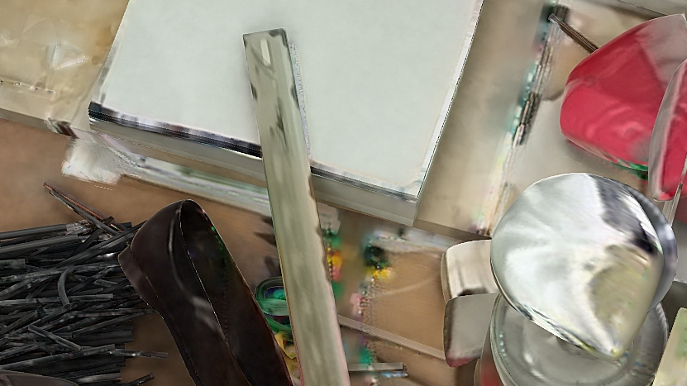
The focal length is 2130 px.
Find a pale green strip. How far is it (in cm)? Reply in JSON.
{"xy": [269, 105], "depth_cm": 161.8}
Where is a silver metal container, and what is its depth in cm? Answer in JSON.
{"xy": [565, 354], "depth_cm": 152.0}
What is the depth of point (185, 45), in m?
1.65
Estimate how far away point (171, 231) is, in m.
1.55
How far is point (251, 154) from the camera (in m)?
1.62
